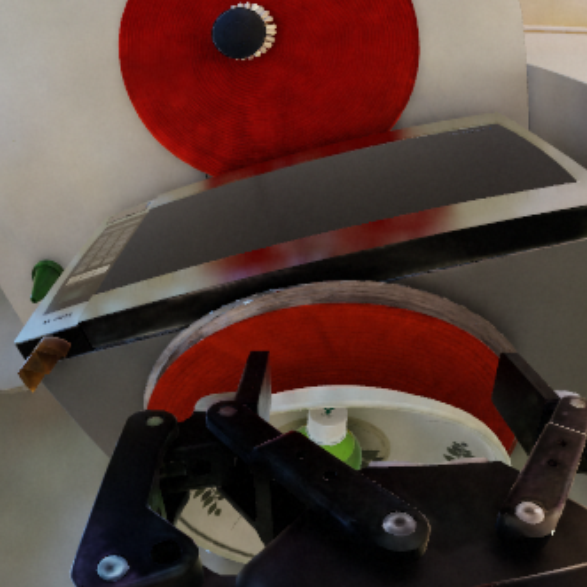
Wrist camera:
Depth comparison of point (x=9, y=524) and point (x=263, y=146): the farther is point (x=9, y=524).
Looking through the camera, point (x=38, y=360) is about 0.347 m away.
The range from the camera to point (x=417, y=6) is 0.455 m.
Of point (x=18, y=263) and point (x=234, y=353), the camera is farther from point (x=18, y=263).
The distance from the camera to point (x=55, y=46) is 0.480 m.
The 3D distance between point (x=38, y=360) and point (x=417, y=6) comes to 0.561 m.
